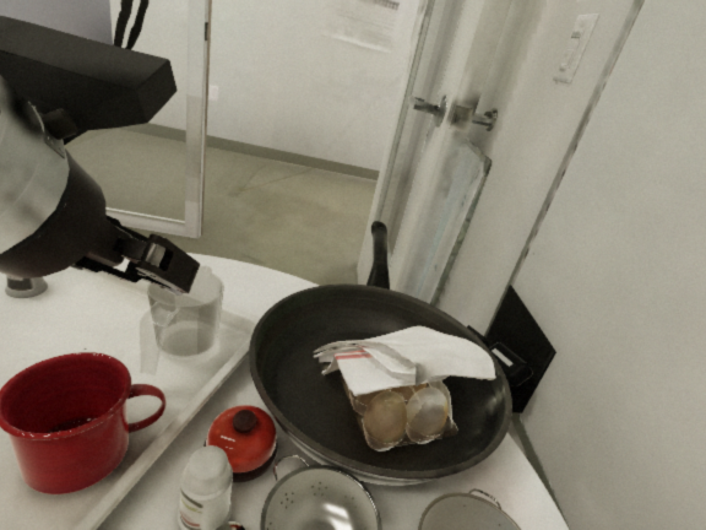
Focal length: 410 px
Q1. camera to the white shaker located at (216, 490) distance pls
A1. Approximately 0.324 m

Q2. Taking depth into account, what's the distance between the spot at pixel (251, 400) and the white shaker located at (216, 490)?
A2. Approximately 0.151 m

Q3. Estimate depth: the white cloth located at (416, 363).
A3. Approximately 0.391 m

